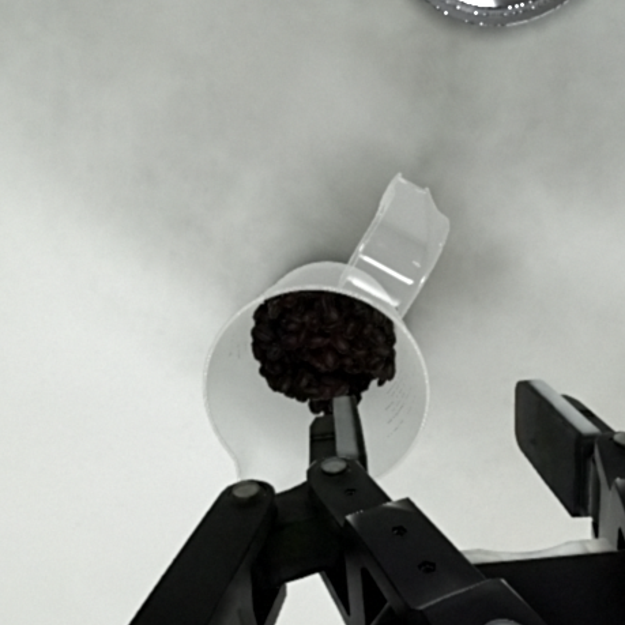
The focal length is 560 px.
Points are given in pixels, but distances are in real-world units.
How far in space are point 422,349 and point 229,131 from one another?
0.466ft

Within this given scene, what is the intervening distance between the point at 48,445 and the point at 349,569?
0.901 feet

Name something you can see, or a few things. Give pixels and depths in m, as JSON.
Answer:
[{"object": "beans", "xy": [294, 377], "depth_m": 0.257}]

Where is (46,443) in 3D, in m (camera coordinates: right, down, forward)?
(-0.151, 0.075, 0.320)

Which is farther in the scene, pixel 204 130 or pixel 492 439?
pixel 492 439

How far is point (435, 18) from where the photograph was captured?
0.243 metres

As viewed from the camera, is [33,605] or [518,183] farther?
[33,605]

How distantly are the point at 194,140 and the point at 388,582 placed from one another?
0.232m

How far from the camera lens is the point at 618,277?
0.264 m

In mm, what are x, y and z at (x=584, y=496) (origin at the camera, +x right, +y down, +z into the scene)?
(64, 43, 128)

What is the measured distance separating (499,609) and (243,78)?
0.243 metres

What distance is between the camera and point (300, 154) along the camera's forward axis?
10.37 inches

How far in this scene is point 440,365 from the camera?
0.935 feet

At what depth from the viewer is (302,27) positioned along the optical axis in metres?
0.249

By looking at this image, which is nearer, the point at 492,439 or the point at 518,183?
the point at 518,183

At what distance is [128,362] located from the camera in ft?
0.988

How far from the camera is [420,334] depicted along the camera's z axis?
281 mm

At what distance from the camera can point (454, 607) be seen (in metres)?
0.069
